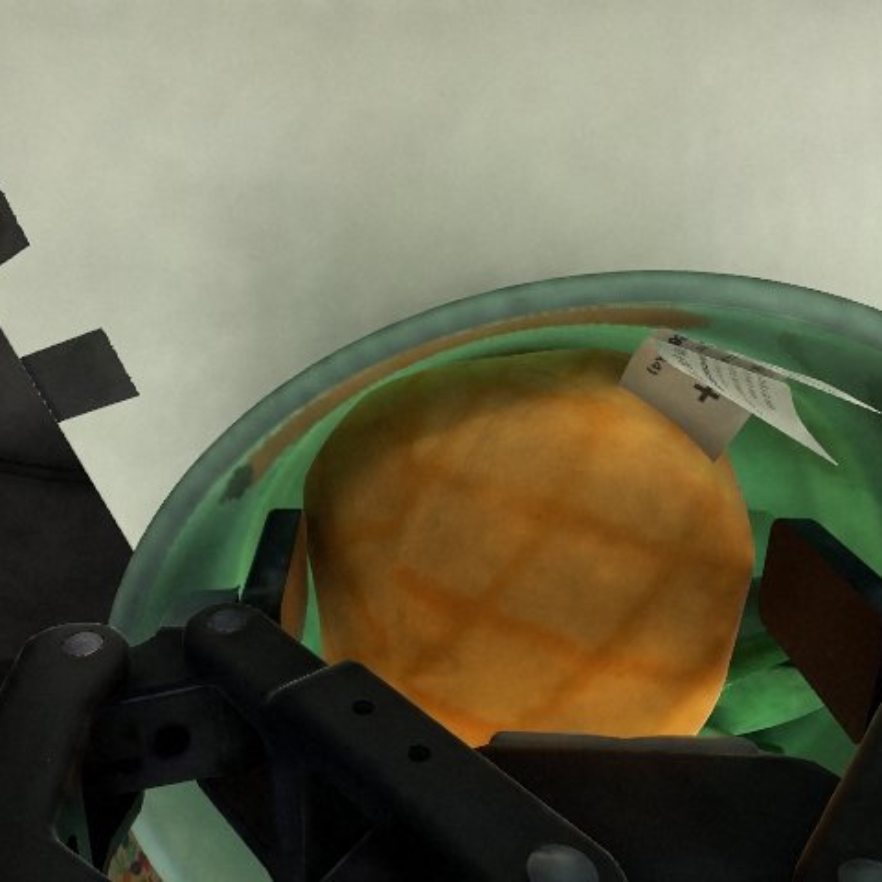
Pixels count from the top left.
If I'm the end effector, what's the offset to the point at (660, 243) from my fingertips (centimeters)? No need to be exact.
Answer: Right 3 cm, up 5 cm, forward 4 cm.
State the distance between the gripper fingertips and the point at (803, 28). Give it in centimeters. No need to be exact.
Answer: 12 cm.
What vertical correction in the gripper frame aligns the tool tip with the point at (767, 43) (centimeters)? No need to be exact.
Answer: Up 9 cm.
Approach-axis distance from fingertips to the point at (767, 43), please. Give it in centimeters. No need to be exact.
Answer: 4 cm.
